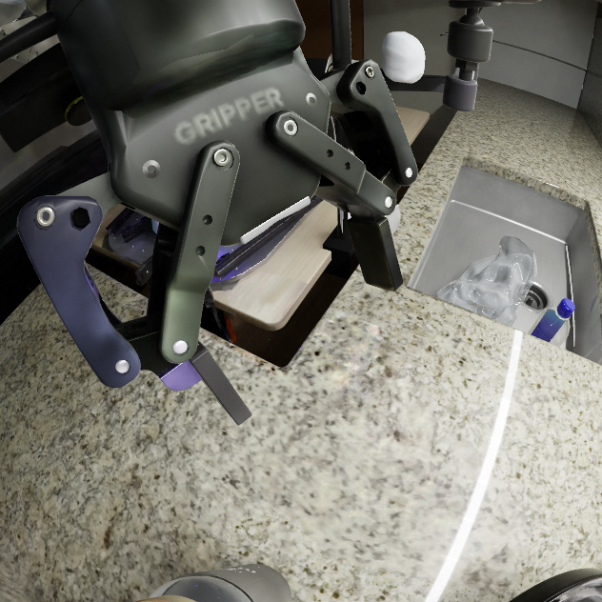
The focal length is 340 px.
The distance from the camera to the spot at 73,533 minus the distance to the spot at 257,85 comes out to 0.195m.
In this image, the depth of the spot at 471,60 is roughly 0.206m.
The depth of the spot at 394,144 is 0.131m.
